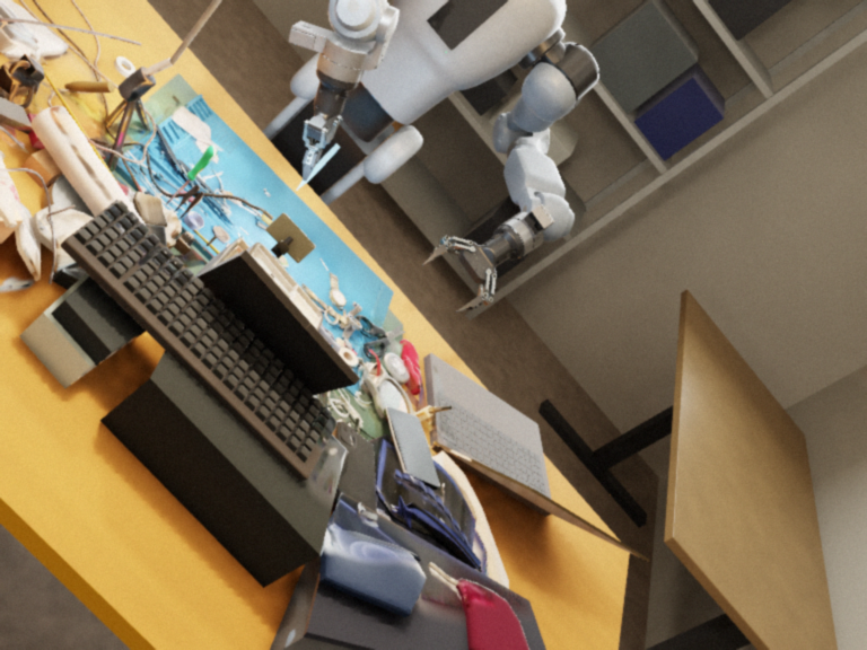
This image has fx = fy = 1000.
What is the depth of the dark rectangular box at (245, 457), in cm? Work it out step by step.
Real size ≈ 29.9 cm
Opposite edges: (156, 366), (323, 537)
Size in pixels = √((323 − 156)² + (537 − 366)²) = 239 px
Depth = focal length × real size / size in pixels = 1000 × 29.9 / 239 = 125.1 cm
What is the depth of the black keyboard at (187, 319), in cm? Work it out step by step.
Real size ≈ 41.8 cm
Opposite edges: (89, 221), (321, 454)
Size in pixels = √((321 − 89)² + (454 − 221)²) = 329 px
Depth = focal length × real size / size in pixels = 1000 × 41.8 / 329 = 127.1 cm
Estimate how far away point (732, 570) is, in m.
2.545
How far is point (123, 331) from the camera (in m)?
1.233
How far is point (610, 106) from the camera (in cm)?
342.2
